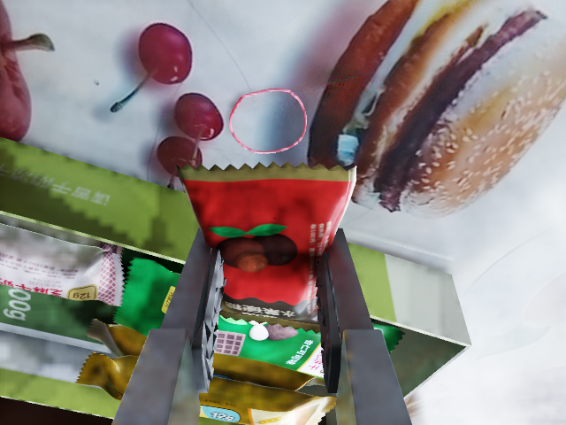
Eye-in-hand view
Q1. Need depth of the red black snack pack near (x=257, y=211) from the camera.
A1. 111 mm

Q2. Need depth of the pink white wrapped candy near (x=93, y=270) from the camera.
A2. 188 mm

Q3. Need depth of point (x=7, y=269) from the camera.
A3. 182 mm

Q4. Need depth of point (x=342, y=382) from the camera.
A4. 90 mm

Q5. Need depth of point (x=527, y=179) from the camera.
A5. 193 mm

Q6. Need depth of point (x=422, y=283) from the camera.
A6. 220 mm

